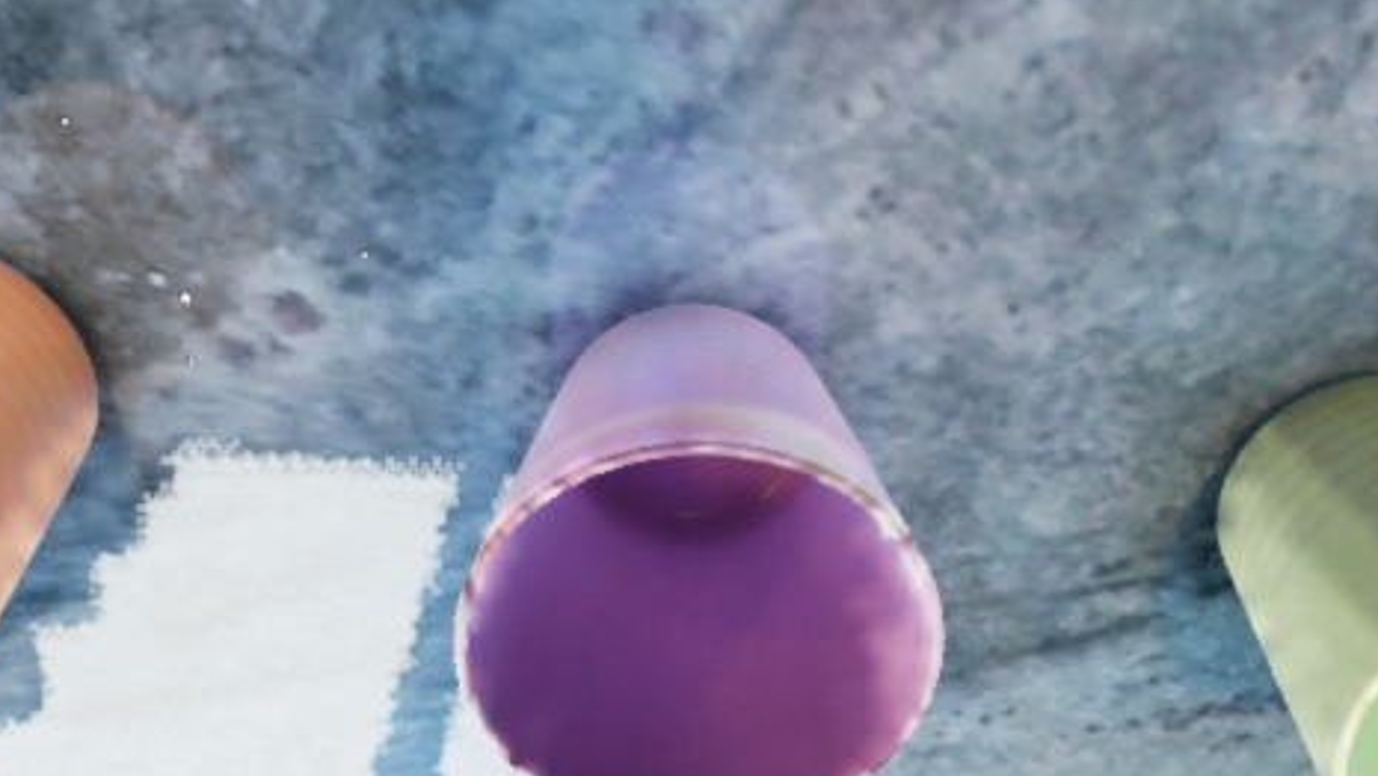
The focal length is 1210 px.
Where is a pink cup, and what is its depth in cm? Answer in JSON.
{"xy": [677, 502], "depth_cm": 26.9}
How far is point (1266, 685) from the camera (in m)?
0.30
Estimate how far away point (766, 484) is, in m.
0.27
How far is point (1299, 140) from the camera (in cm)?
22.8
